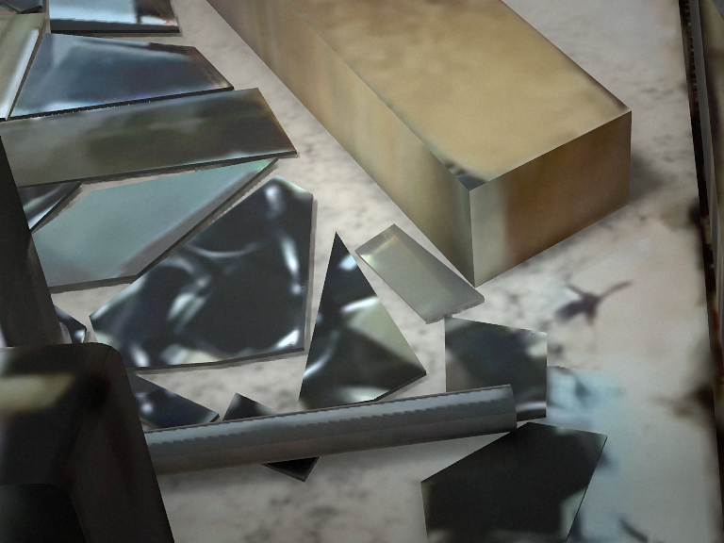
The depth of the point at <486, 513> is 29.0 cm.
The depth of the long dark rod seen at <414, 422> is 29.7 cm.
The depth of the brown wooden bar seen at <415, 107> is 33.7 cm.
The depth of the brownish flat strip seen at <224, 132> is 38.0 cm.
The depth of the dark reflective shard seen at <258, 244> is 34.9 cm.
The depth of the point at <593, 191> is 33.9 cm.
